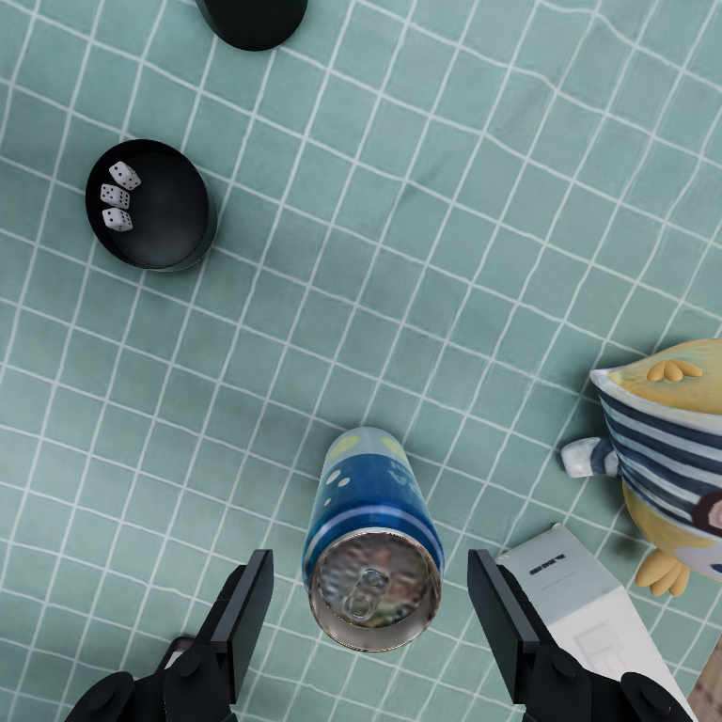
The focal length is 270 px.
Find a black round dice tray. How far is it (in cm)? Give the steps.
Pixel: (165, 230)
Opposite edges: (108, 250), (193, 164)
Apparent size = sqrt((193 - 108)^2 + (250 - 164)^2) = 121 px
Real size ≈ 8.4 cm
Depth = focal length * real size / apparent size = 270 * 8.4 / 121 = 18.7 cm
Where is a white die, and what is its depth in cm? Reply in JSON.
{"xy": [118, 222], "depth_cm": 18.4}
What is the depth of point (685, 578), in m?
0.20
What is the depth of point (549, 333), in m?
0.21
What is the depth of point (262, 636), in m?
0.24
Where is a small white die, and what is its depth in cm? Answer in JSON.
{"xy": [121, 168], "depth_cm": 18.0}
